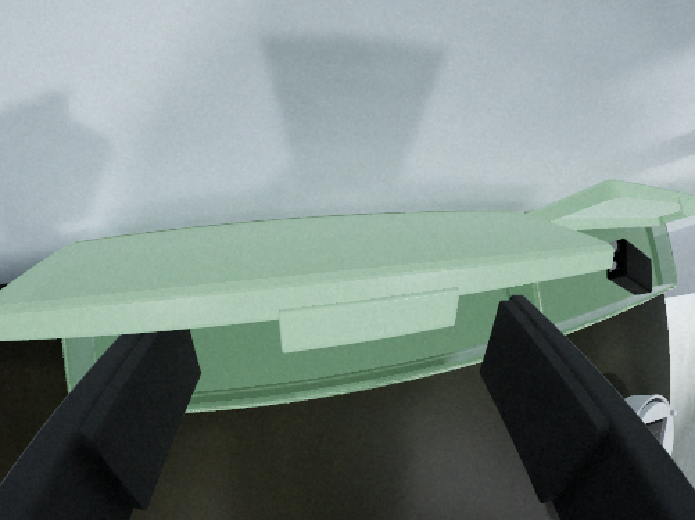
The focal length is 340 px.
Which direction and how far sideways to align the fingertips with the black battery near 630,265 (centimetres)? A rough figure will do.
Just about 19 centimetres right.
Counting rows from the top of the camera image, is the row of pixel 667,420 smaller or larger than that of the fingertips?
The row number is larger for pixel 667,420.
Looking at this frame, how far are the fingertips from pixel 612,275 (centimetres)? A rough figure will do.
Approximately 20 centimetres.
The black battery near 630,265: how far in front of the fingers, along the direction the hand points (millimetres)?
About 79 millimetres.
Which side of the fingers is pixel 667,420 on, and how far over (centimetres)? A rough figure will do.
22 centimetres right to line up with pixel 667,420.
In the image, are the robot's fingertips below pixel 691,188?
Yes.
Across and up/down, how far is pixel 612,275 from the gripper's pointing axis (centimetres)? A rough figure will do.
The gripper should go 18 centimetres right and 2 centimetres down.
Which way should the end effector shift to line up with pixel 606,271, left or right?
It's right for pixel 606,271.
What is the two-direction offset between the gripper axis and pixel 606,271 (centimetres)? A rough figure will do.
Move 18 centimetres right and 2 centimetres down.
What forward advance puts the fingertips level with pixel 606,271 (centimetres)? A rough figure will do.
Around 9 centimetres forward.
